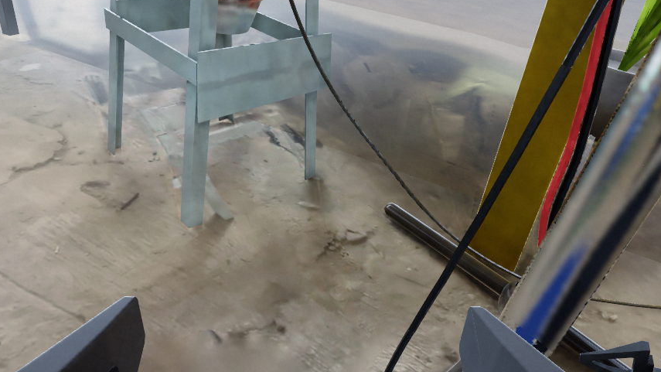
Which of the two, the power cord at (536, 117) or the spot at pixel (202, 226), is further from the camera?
The spot at pixel (202, 226)
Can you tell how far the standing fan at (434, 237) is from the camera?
0.966 m
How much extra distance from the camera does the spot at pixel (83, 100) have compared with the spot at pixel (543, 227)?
0.915 m
